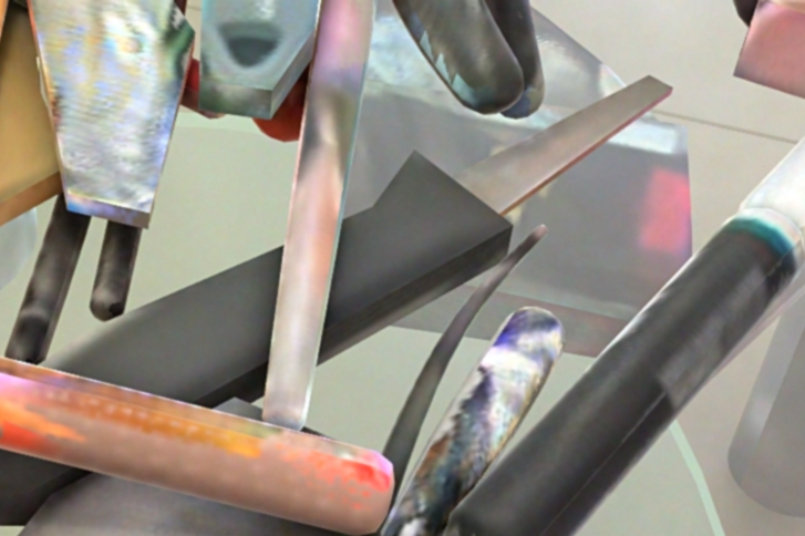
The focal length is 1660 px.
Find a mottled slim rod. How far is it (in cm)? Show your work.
Location: (515, 384)
Edge pixels: (409, 392), (504, 449)
Size in the image = sqrt((504 - 409)^2 + (449 - 392)^2) = 111 px
Actual size ≈ 1.6 cm
Depth = focal length * actual size / size in the image = 1660 * 1.6 / 111 = 23.9 cm
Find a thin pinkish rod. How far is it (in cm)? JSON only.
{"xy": [317, 256], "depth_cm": 24.4}
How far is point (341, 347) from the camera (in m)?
0.252
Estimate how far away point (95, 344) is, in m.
0.242
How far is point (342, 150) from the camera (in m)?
0.258
